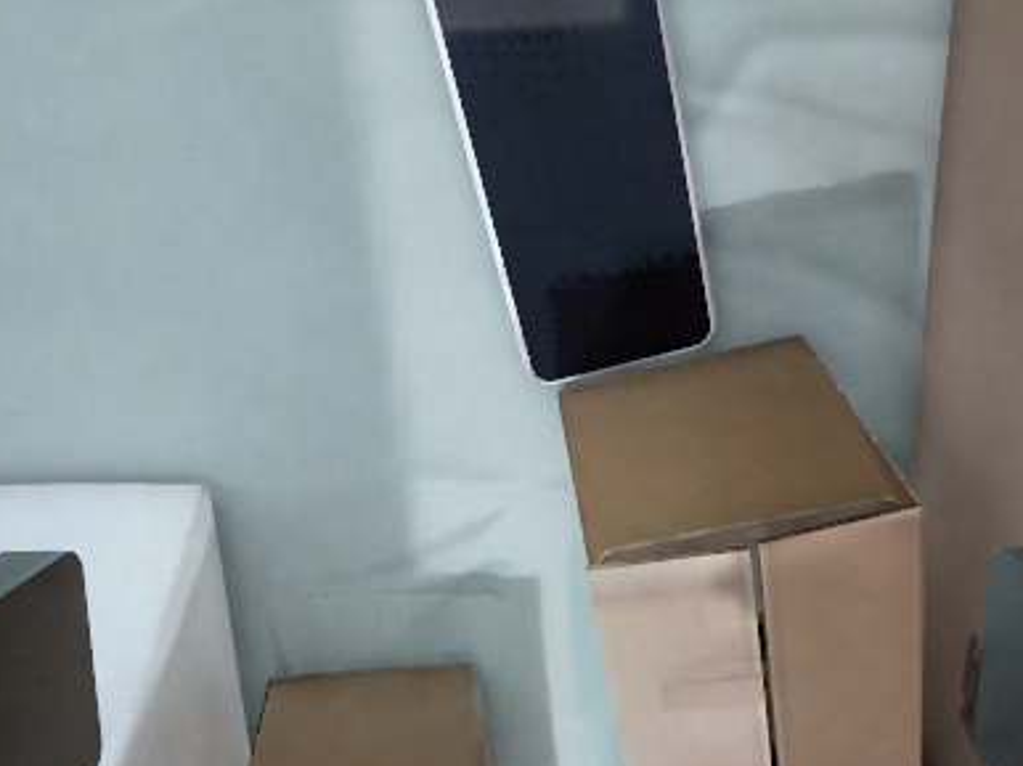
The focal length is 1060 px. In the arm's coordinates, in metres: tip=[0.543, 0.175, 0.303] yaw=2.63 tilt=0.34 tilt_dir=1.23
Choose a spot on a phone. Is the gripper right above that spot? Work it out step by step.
Phone: pixel (600, 178)
Going straight down, the gripper lands at: (475, 81)
Offset right in the picture ≈ 0.046 m
Offset up in the picture ≈ -0.034 m
Picture right, in the arm's axes = (cos(yaw), sin(yaw)) = (cos(2.63), sin(2.63)) = (-0.872, 0.490)
Picture up, in the arm's axes = (-sin(yaw), cos(yaw)) = (-0.490, -0.872)
Move = offset right × picture right + offset up × picture up = 0.046 × (-0.872, 0.490) + (-0.034) × (-0.490, -0.872) = (-0.023, 0.052) m
Goal = tip + move = (0.543, 0.175) + (-0.023, 0.052) = (0.520, 0.227) m
Length of the move = √((-0.023)² + 0.052²) = 0.057 m
Lined up (within 0.02 m)? 0.057 ≥ 0.02, so no
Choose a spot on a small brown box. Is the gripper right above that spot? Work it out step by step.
Small brown box: pixel (348, 754)
Going straight down, the gripper lands at: (475, 81)
Offset right in the picture ≈ -0.062 m
Offset up in the picture ≈ -0.273 m
Picture right, in the arm's axes = (cos(yaw), sin(yaw)) = (cos(2.63), sin(2.63)) = (-0.872, 0.490)
Picture up, in the arm's axes = (-sin(yaw), cos(yaw)) = (-0.490, -0.872)
Move = offset right × picture right + offset up × picture up = -0.062 × (-0.872, 0.490) + (-0.273) × (-0.490, -0.872) = (0.188, 0.208) m
Goal = tip + move = (0.543, 0.175) + (0.188, 0.208) = (0.731, 0.383) m
Length of the move = √(0.188² + 0.208²) = 0.280 m
Lined up (within 0.02 m)? 0.280 ≥ 0.02, so no
